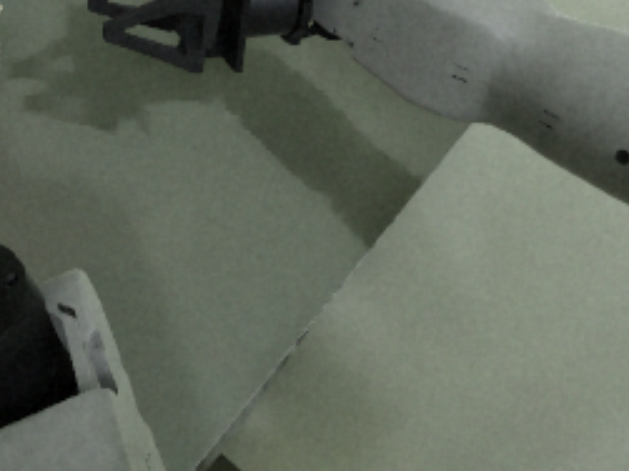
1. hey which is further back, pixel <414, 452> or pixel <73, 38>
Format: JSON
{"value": "pixel <414, 452>"}
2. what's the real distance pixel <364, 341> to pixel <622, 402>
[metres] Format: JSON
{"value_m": 0.341}
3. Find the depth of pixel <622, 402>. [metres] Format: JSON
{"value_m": 1.137}
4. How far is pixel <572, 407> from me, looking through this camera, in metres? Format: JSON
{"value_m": 1.179}
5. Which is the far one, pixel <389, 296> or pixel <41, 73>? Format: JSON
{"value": "pixel <389, 296>"}
